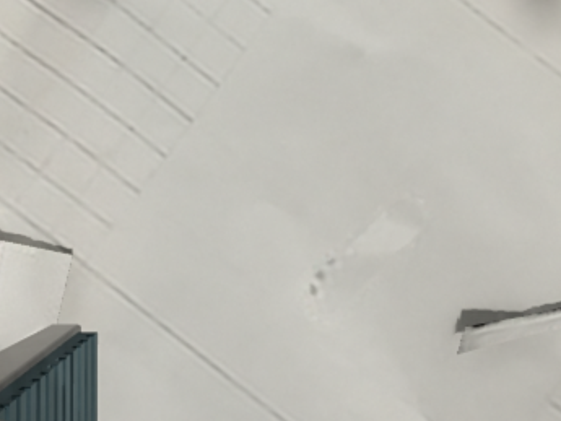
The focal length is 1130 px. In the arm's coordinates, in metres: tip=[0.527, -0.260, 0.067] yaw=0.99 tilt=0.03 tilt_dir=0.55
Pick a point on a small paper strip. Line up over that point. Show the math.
Small paper strip: at (560, 316)
Going straight down, the gripper lands at: (359, 314)
Error right in the image: about 0.044 m
Error up in the image: about 0.000 m
Image right, in the arm's axes = (cos(yaw), sin(yaw)) = (cos(0.99), sin(0.99)) = (0.549, 0.836)
Image up, in the arm's axes = (-sin(yaw), cos(yaw)) = (-0.836, 0.549)
Move = error right * image right + error up * image up = 0.044 * (0.549, 0.836) + 0.000 * (-0.836, 0.549) = (0.024, 0.037) m
Goal = tip + move = (0.527, -0.260) + (0.024, 0.037) = (0.551, -0.223) m
Length of the move = sqrt(0.024^2 + 0.037^2) = 0.044 m
Lined up before moving (within 0.02 m)? 0.044 >= 0.02, so no
